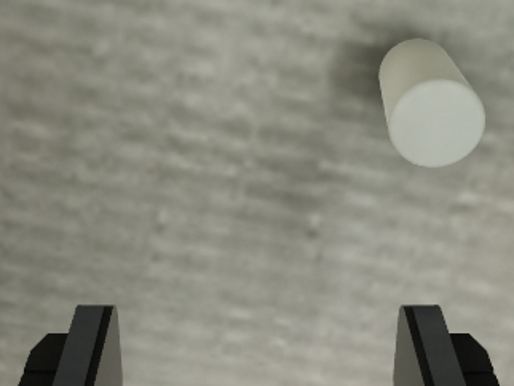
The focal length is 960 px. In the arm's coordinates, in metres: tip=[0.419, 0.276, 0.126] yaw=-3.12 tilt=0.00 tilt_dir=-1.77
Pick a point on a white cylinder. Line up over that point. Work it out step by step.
White cylinder: pixel (415, 110)
Where the gripper would land: (256, 196)
Error right in the image ≈ 0.031 m
Error up in the image ≈ 0.035 m
Image right, in the arm's axes = (cos(yaw), sin(yaw)) = (cos(-3.12), sin(-3.12)) = (-1.000, -0.022)
Image up, in the arm's axes = (-sin(yaw), cos(yaw)) = (0.022, -1.000)
Move = error right × image right + error up × image up = 0.031 × (-1.000, -0.022) + 0.035 × (0.022, -1.000) = (-0.030, -0.036) m
Goal = tip + move = (0.419, 0.276) + (-0.030, -0.036) = (0.389, 0.240) m
Distance to move = √((-0.030)² + (-0.036)²) = 0.047 m
Lined up already (within 0.02 m)? 0.047 ≥ 0.02, so no
